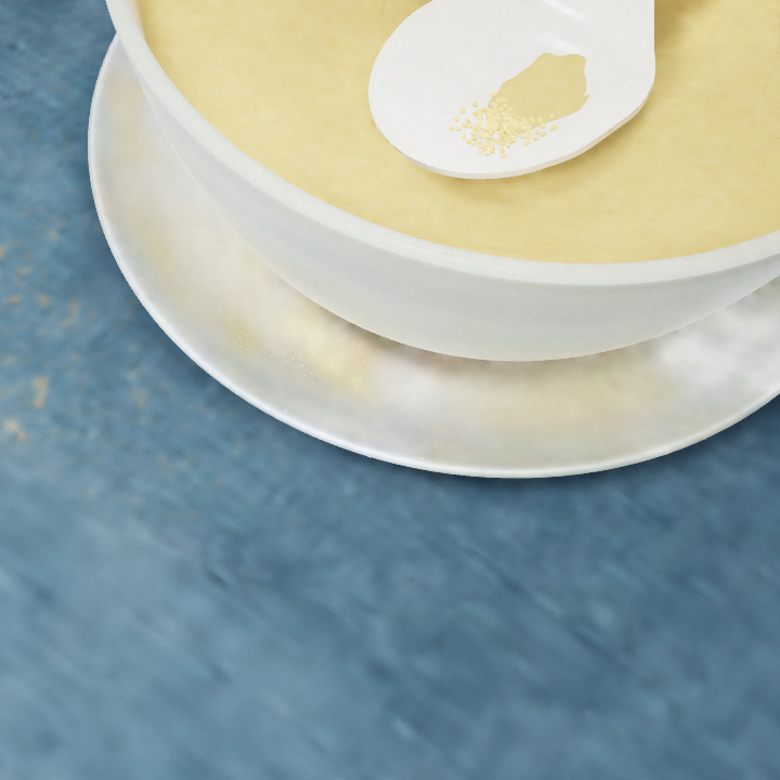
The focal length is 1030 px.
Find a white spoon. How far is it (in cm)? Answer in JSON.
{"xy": [450, 70], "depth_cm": 14.9}
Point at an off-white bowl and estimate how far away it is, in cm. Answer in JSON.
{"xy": [670, 297], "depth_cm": 12.0}
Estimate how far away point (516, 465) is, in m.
0.154
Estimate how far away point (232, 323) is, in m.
0.172
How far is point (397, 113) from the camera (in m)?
0.143
